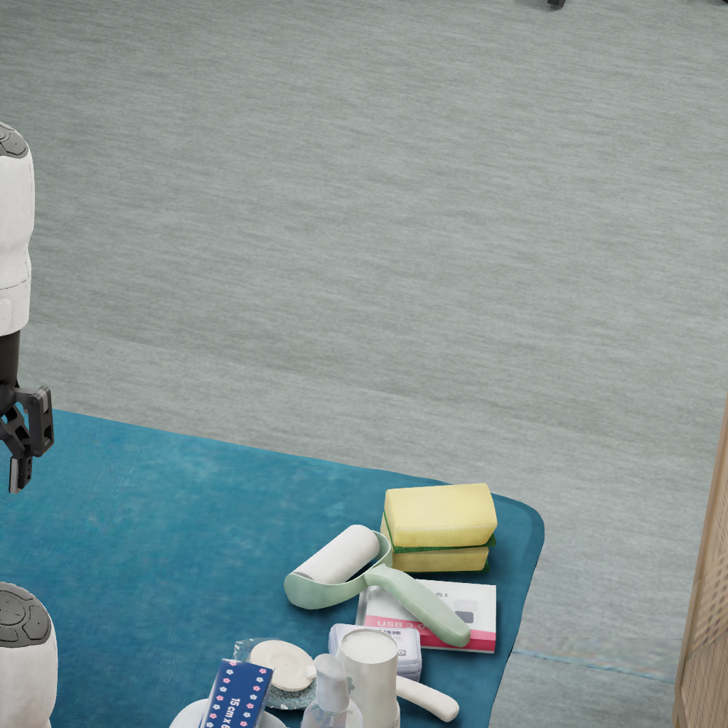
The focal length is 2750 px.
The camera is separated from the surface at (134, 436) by 3.03m.
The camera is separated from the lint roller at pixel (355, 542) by 2.84m.
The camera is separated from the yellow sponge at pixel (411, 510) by 2.85m.
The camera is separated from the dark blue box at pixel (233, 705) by 2.45m.
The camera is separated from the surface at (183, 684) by 2.70m.
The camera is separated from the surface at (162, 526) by 2.90m.
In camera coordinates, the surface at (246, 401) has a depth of 4.42m.
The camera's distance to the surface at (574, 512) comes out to 4.24m.
